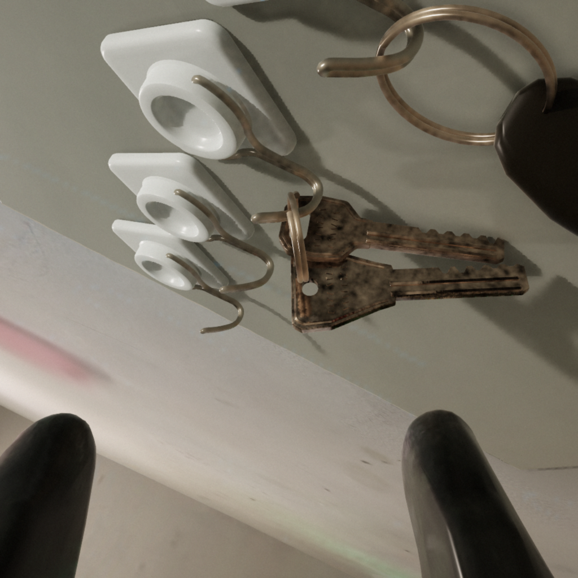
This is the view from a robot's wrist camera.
Camera view: the black car key near (543,143) left or right of the gripper?
Answer: I'm going with right.
Is the spot at (408,20) left or right of the robot hand?
Answer: The answer is right.
Am I, at my fingertips, closer than 36 mm to the white wall hook near (215,79)? Return a boolean.
Answer: false
